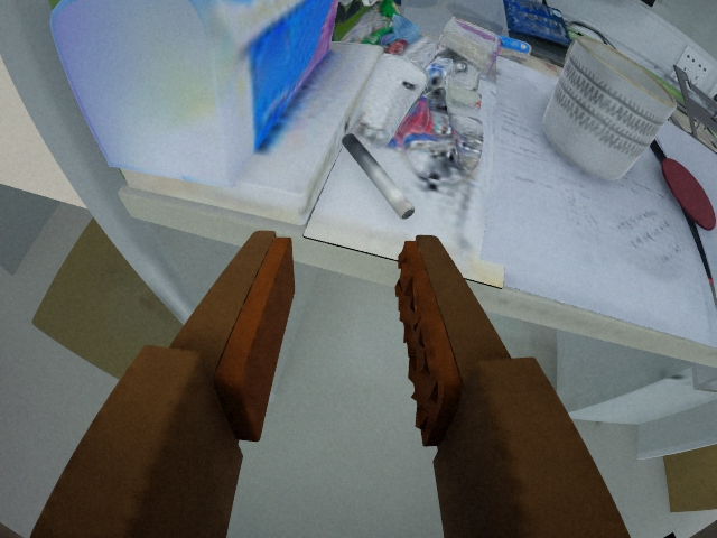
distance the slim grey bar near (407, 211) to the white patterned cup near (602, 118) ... 6.1 inches.
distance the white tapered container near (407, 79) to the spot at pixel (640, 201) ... 8.4 inches.
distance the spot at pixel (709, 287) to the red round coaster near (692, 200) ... 3.9 inches.
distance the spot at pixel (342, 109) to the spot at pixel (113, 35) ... 5.1 inches.
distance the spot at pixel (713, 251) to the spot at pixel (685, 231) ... 1.8 inches.
